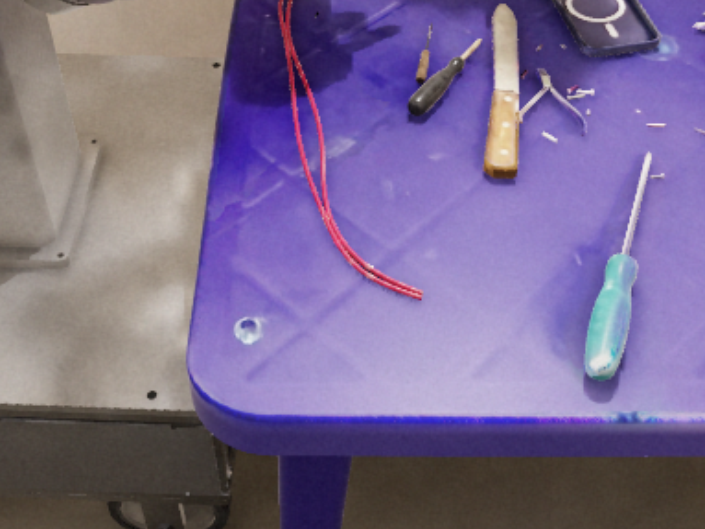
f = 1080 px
The depth of the wooden handled knife located at x=508, y=93 is 0.935 m.
As for the green handled screwdriver located at x=604, y=332 and the clear phone case located at x=610, y=2, the farther away is the clear phone case.
In terms of distance to the camera, between the surface at x=512, y=155 and the surface at x=30, y=212 the larger belongs to the surface at x=30, y=212.
The surface at x=162, y=513 sits 1.247 m from the camera.
When the surface at x=324, y=362 and the surface at x=566, y=118 are compared by distance to the camera, the closer is the surface at x=324, y=362.
From where the picture was taken, the black handled screwdriver located at x=440, y=80 is about 0.941 m away.
